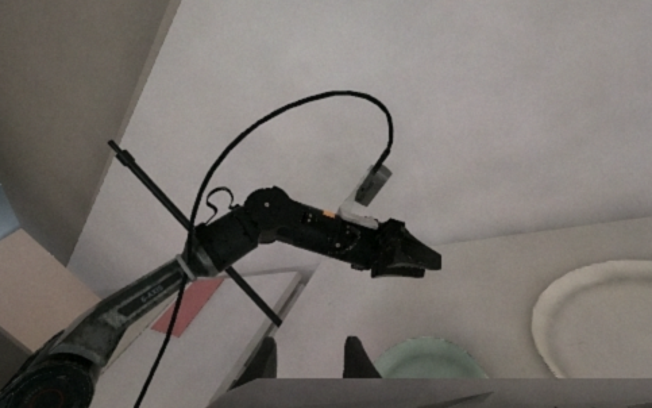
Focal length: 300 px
Let me know the depth of the surface at column 316, row 203. (Unit: centimetres)

Its depth is about 75.7 centimeters.

Depth check: which is nearer the camera, the surface at column 616, row 111 or the surface at column 240, row 26?

It looks like the surface at column 616, row 111 is nearer.

Distance of the surface at column 412, row 269 from the lens? (Unit: centimetres)

The depth is 42.8 centimeters.

If I drew a straight line from the surface at column 328, row 154 to the surface at column 289, row 30, how long would it be? (Unit: centimetres)

Best guess: 24.8 centimeters.

Between the surface at column 289, row 30 and the surface at column 328, row 154, what's closest to the camera?

The surface at column 289, row 30 is closest.

Can you measure the surface at column 240, row 26 to the surface at column 616, row 111? (Unit: centimetres)

I'd say 57.8 centimeters.

